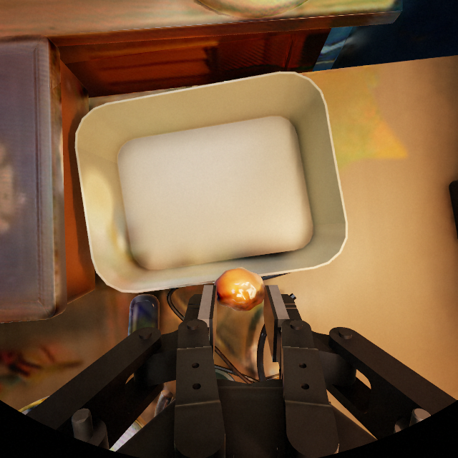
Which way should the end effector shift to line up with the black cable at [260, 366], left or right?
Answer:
right
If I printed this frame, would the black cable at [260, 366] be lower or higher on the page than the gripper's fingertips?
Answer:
lower
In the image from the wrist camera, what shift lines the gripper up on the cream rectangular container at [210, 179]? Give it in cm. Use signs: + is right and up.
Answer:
[-2.1, 5.4]
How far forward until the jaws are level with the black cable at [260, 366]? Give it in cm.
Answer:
4.8
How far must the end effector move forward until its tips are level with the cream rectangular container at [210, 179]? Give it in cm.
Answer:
10.9
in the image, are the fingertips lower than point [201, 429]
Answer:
no
